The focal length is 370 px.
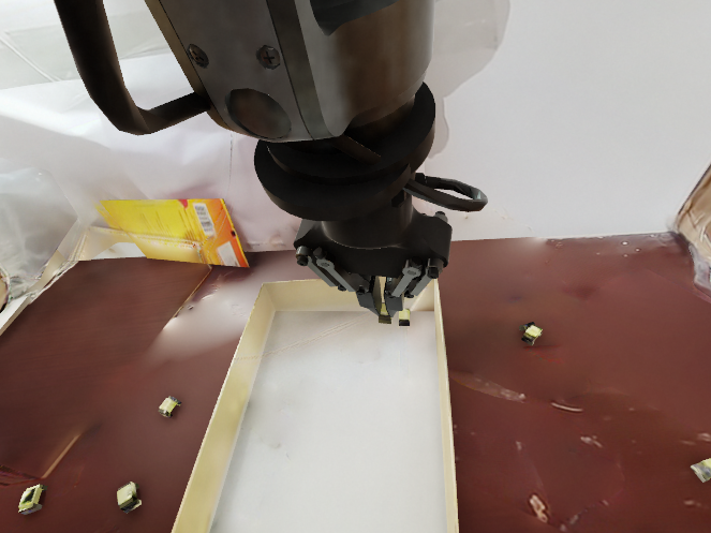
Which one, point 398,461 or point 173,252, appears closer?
point 398,461

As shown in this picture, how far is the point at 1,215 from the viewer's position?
39.3 centimetres

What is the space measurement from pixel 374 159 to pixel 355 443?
22.1cm

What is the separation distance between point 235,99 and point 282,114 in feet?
0.04

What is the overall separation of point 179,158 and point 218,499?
0.30 m

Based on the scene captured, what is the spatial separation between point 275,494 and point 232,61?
269 millimetres

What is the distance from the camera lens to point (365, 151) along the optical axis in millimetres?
129

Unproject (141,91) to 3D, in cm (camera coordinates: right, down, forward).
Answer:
(-18.7, -15.3, 34.8)

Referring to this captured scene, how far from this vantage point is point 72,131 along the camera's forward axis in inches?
14.56

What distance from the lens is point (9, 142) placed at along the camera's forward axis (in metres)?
0.39

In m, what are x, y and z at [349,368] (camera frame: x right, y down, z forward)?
(-0.003, 0.091, 0.318)

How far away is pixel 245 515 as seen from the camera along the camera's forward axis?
249 mm

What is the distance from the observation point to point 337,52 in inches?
3.88

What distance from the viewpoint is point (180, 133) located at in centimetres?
36.0

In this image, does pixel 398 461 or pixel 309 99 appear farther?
pixel 398 461

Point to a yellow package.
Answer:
(192, 239)

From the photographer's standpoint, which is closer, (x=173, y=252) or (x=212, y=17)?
(x=212, y=17)

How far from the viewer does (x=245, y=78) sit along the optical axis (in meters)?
0.09
